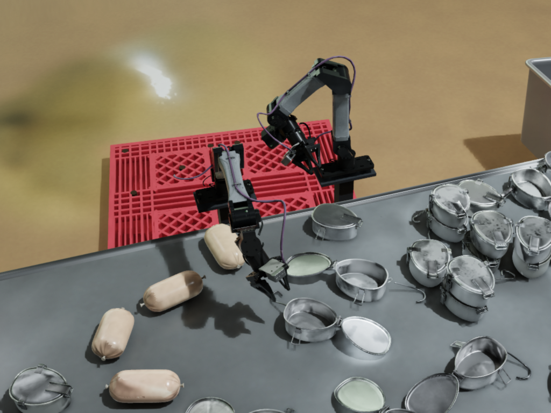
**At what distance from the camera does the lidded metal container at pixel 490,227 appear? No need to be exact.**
approximately 2.3 metres

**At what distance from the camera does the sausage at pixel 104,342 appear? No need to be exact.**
approximately 2.1 metres

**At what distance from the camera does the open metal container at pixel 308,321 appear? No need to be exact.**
approximately 2.2 metres

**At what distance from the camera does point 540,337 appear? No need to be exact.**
approximately 2.2 metres

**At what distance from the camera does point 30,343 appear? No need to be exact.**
approximately 2.2 metres

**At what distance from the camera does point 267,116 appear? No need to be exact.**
approximately 2.5 metres

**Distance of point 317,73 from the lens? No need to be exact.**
approximately 2.4 metres

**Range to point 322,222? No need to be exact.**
approximately 2.5 metres

